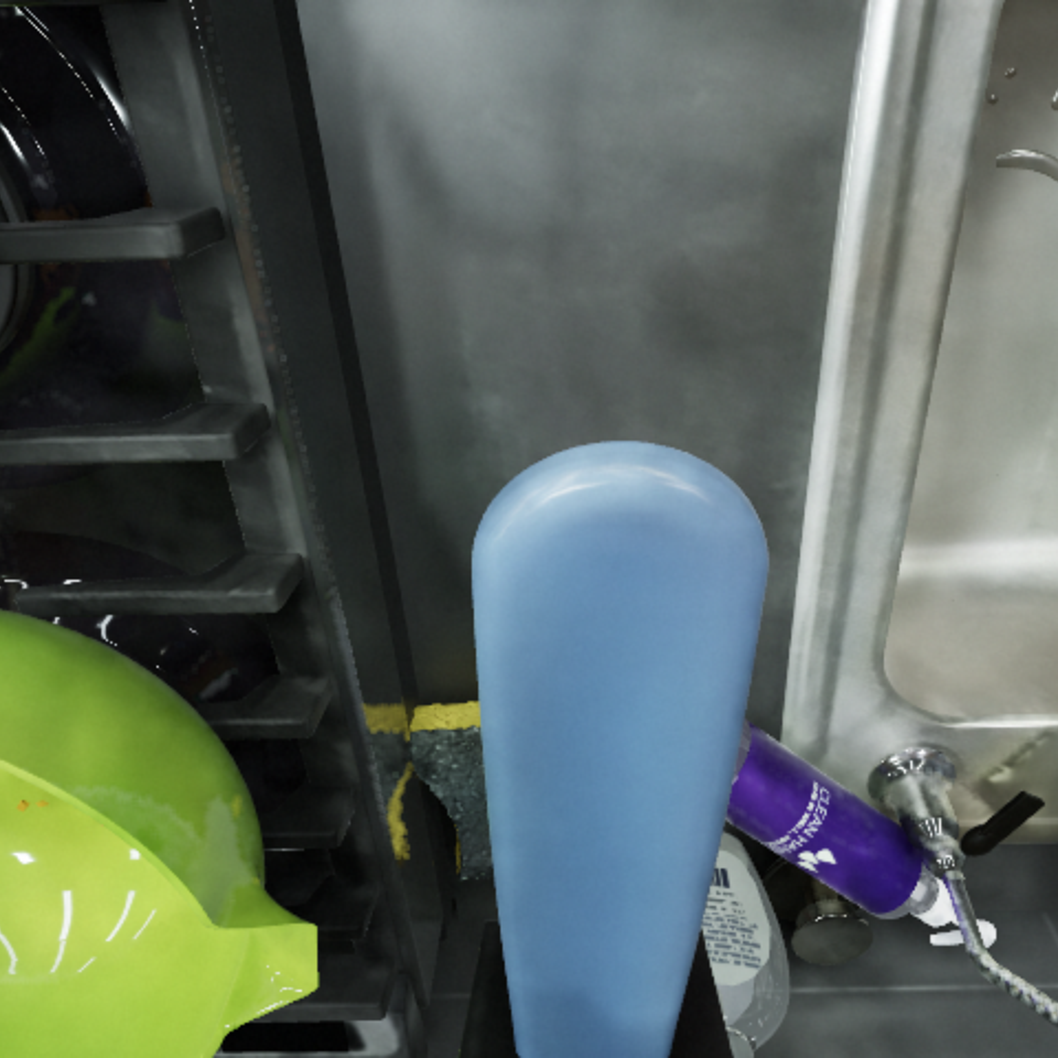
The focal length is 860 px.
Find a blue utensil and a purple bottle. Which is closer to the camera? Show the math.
Blue utensil: at (622, 655), depth ≈ 5.2 cm
Purple bottle: at (847, 836), depth ≈ 42.6 cm
Compare the depths: 5.2 < 42.6
Closer to the camera: blue utensil
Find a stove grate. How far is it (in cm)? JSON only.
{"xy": [150, 80], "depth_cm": 22.7}
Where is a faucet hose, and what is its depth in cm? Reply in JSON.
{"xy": [957, 898], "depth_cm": 40.2}
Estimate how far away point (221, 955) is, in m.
0.298
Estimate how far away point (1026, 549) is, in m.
0.545
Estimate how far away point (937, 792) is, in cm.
44.4
